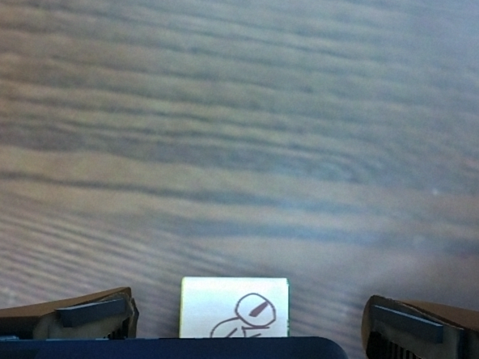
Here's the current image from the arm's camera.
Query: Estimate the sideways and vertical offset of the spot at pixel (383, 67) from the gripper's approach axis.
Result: Right by 1.9 inches, up by 2.7 inches
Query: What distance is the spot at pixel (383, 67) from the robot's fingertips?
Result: Approximately 4.1 inches
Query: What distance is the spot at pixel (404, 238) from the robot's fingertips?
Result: Approximately 2.5 inches
